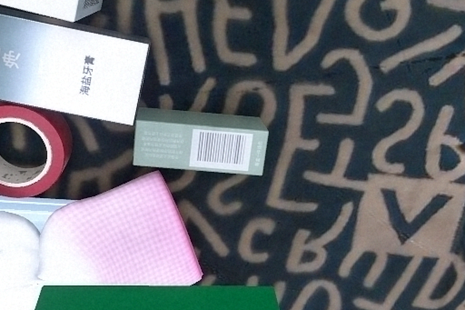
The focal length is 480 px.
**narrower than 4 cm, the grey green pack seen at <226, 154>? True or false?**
true

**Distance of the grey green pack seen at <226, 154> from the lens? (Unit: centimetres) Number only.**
21.5

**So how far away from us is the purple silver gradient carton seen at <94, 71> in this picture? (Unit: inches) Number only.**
8.3

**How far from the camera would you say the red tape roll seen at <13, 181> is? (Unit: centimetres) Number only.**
22.7

